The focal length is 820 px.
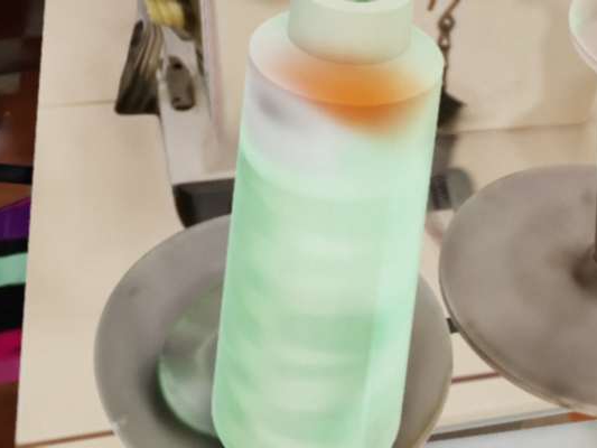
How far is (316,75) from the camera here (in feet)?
0.492

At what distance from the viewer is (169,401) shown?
0.788 feet

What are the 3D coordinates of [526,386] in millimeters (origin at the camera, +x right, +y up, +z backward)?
(70, -50, -249)

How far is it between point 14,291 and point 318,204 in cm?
77.7

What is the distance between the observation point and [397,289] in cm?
18.3

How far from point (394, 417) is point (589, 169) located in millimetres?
145

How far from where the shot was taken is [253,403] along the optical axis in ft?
0.670

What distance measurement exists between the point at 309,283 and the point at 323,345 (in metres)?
0.018

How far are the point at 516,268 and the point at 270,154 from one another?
14.8cm

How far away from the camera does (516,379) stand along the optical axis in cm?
25.0

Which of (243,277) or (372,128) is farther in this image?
(243,277)

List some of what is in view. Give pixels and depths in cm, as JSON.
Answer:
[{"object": "light green thread cone", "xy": [298, 319], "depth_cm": 18.1}]

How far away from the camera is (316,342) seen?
0.604ft

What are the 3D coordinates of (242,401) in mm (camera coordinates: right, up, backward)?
(-14, -45, -207)

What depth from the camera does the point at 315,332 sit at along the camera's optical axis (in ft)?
0.598

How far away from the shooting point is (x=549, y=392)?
0.246 m

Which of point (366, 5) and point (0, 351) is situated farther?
point (0, 351)

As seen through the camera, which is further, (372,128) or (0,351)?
(0,351)
